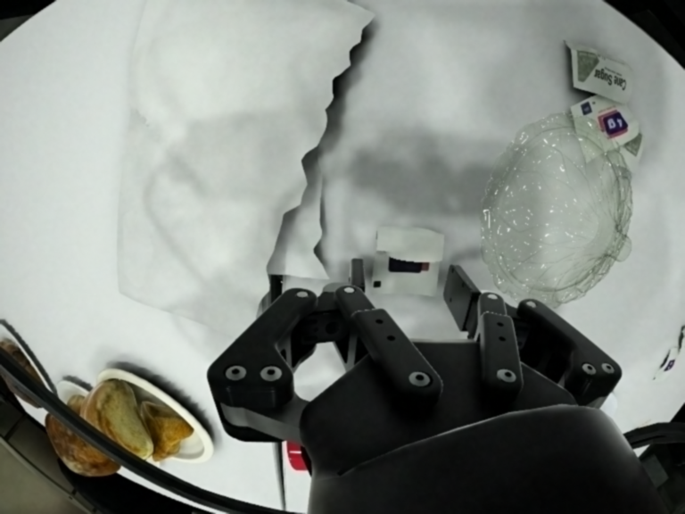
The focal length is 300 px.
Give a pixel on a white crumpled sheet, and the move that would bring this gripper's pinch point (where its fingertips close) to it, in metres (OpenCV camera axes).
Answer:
(253,186), offset (-0.081, -0.046, -0.025)

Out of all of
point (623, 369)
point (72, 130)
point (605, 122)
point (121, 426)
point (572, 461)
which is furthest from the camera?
point (623, 369)

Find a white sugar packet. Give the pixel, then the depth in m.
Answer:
[599,108], 0.118 m

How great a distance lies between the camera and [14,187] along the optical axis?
0.527 feet

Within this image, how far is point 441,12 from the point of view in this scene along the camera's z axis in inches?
4.55

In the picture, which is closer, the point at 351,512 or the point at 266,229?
the point at 351,512

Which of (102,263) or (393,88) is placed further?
(102,263)

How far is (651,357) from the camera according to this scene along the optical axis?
198 millimetres

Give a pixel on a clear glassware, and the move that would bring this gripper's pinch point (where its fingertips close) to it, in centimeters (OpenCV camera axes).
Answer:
(573, 202), offset (8.3, -3.9, -4.9)

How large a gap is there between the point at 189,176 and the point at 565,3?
261 millimetres

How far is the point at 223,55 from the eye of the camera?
4.90 inches

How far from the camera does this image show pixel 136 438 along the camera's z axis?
18.1 centimetres

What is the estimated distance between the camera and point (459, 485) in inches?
1.10

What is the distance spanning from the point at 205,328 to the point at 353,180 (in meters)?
0.147

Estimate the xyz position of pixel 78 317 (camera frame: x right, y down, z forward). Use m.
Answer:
(-0.260, 0.059, 0.208)

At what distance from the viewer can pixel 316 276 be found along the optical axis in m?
0.167

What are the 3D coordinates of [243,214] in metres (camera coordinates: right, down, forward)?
(-0.052, -0.022, 0.149)

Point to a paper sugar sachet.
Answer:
(617, 78)

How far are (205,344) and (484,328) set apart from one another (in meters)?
0.193

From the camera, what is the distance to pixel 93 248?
0.179 m

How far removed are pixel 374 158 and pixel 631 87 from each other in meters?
0.185
